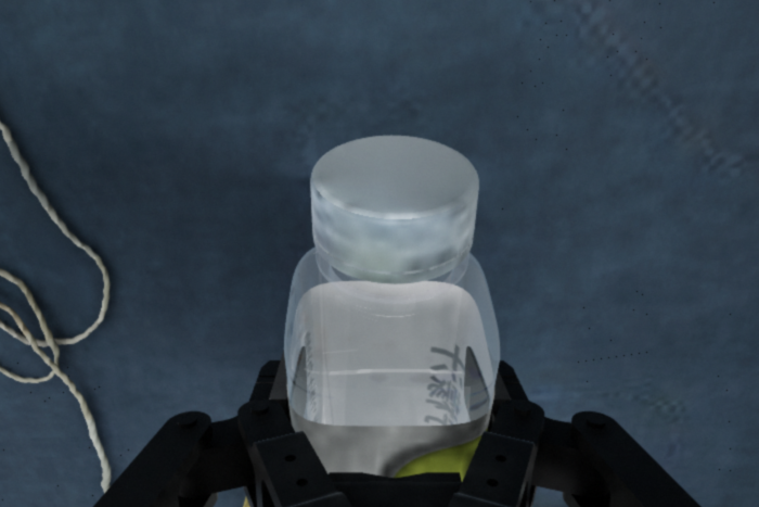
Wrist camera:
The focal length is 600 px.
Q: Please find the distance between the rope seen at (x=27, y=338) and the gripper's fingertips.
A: 24.2 centimeters in a straight line.
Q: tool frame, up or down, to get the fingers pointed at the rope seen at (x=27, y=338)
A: It's down in the gripper's frame.
